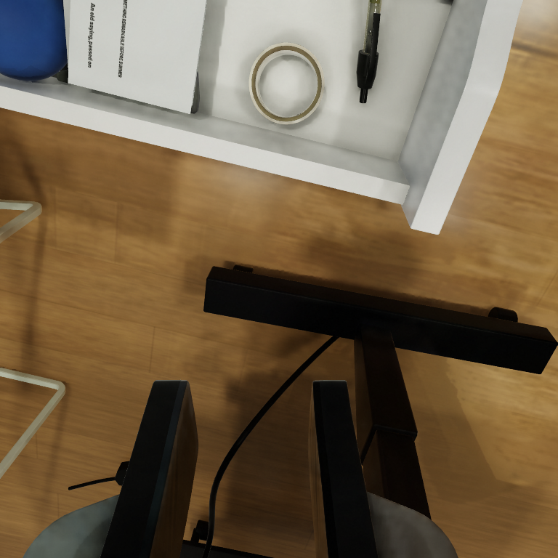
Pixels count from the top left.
| wrist-cam fingertip alignment to the black pen at pixel (x=364, y=81) | right by 2.4 inches; up by 1.2 inches |
| hand lateral shift for the spot at pixel (x=413, y=46) | right by 3.6 inches |
| the spot at pixel (x=25, y=106) along-axis distance ahead of gripper | 8.5 inches |
